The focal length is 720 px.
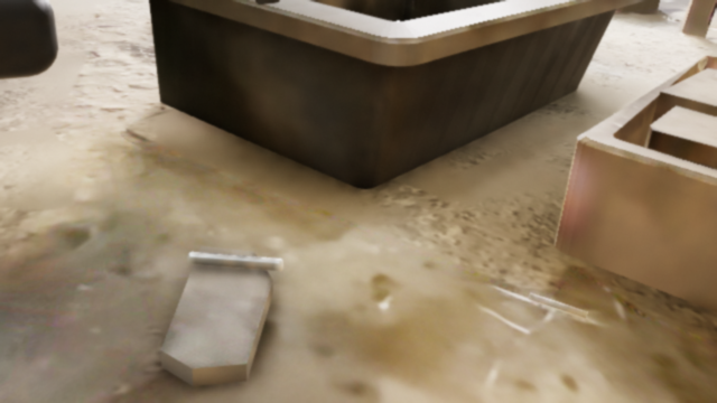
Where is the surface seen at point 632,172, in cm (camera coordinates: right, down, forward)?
(16.3, -1.7, 42.7)

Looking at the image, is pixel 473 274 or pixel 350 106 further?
pixel 350 106

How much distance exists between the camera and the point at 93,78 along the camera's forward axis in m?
0.716

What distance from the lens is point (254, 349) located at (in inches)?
14.12

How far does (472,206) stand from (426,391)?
20.3cm

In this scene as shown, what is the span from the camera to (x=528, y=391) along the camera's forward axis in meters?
0.350

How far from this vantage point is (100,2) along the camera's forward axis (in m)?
1.003

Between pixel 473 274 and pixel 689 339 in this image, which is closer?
pixel 689 339

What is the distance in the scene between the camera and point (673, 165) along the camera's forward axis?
41.5 cm

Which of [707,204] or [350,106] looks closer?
[707,204]

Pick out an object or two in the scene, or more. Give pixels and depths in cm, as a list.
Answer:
- metal pin [199, 260]: 40.6 cm

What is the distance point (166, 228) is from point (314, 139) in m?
0.138

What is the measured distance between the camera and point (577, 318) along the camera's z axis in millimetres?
406

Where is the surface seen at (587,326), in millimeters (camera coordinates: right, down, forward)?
(128, 70, 400)

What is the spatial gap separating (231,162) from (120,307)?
196 millimetres

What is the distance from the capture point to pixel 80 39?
2.740 ft

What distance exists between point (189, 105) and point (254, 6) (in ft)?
0.528

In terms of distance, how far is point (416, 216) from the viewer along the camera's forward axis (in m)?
0.502
